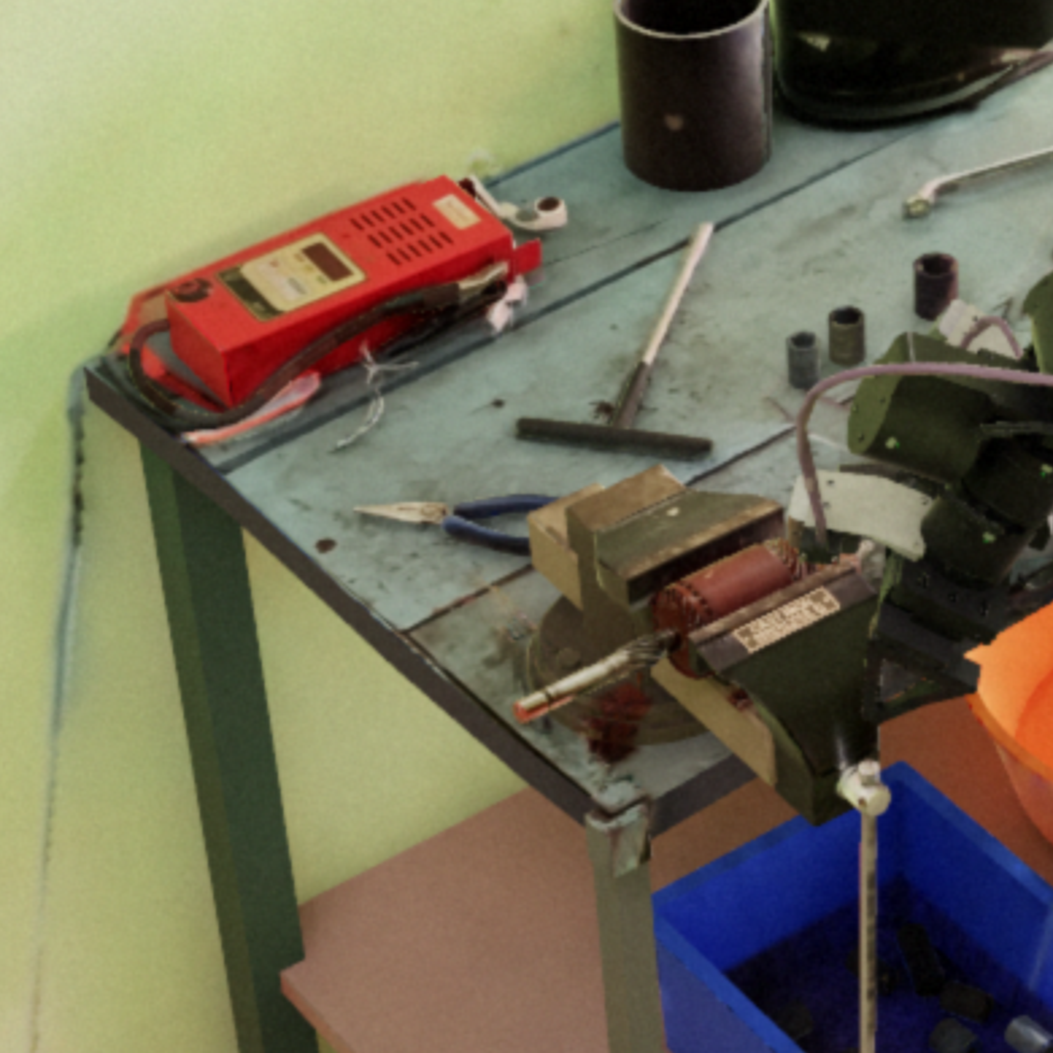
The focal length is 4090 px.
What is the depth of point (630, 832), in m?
2.73
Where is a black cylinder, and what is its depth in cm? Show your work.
Pixel: (706, 9)
Edge pixels: (615, 77), (771, 71)
Apparent span = √((771 - 615)² + (77 - 71)²) = 156 px
Actual span ≈ 12.5 cm
Depth = focal length · actual span / apparent span = 4090 · 12.5 / 156 = 327.7 cm
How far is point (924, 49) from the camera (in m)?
3.30
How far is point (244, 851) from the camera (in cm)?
345.0
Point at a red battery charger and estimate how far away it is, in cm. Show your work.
Pixel: (446, 236)
Edge pixels: (191, 369), (512, 235)
Apparent span = √((512 - 191)² + (369 - 235)²) = 348 px
Actual span ≈ 27.2 cm
Depth = focal length · actual span / apparent span = 4090 · 27.2 / 348 = 319.7 cm
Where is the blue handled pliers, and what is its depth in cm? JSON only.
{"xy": [465, 519], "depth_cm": 299.2}
